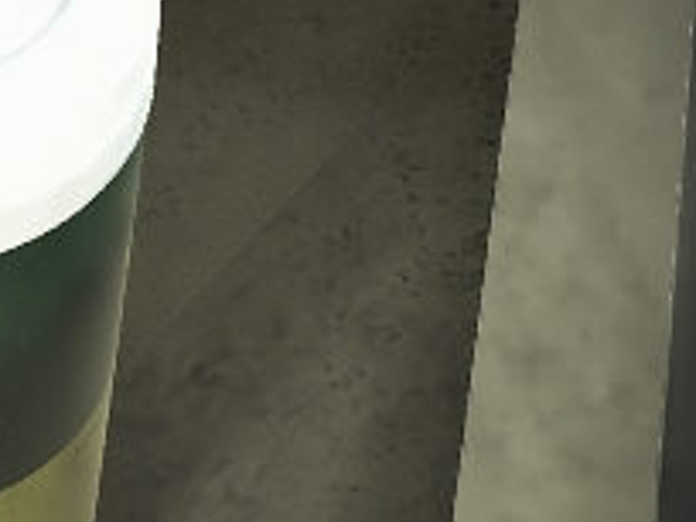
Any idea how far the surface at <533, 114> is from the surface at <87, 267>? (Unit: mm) Approximately 143 millimeters.
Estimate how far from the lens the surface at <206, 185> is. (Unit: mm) The depth is 651 millimeters.
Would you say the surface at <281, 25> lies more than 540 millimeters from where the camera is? yep
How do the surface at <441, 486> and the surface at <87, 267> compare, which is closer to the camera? The surface at <87, 267> is closer to the camera.
